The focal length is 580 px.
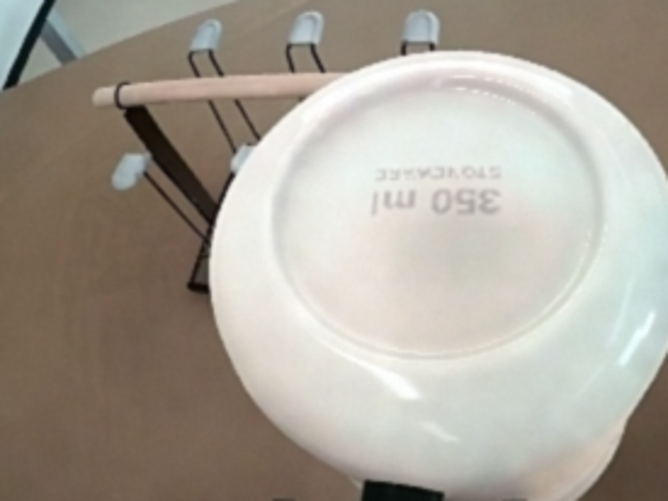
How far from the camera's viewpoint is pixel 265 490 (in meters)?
0.379

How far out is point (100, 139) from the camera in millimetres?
619

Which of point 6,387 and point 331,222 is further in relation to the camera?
point 6,387

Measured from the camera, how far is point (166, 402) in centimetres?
43.5

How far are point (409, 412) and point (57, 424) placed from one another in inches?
18.53

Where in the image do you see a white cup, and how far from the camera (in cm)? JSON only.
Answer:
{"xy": [453, 222], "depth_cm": 9.3}

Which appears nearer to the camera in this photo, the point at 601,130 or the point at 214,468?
the point at 601,130

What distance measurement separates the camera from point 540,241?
0.088m

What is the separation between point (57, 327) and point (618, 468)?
0.485 m

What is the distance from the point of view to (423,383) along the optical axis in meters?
0.080

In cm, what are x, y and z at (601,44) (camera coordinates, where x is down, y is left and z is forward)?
(-20.4, -24.7, 49.5)

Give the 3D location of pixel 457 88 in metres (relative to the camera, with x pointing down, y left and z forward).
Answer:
(-0.031, -0.023, 0.107)

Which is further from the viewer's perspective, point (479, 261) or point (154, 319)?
point (154, 319)

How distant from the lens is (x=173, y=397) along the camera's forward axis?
0.435 m

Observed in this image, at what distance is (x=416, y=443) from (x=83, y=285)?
1.660ft

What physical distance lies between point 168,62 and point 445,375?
0.657m

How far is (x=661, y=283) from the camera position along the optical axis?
0.081 meters

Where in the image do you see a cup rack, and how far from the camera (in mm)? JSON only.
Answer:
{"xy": [195, 88], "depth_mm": 336}

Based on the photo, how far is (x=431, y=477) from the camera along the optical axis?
82 mm
